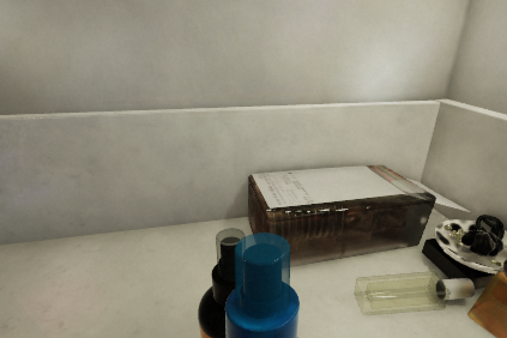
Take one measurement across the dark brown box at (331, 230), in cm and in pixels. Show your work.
True span ≈ 21.4 cm
Opposite edges: (248, 220), (419, 241)
Apparent span = √((419 - 248)² + (241 - 220)²) = 172 px
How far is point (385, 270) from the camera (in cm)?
35.9
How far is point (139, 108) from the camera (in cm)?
37.1
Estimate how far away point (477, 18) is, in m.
0.41
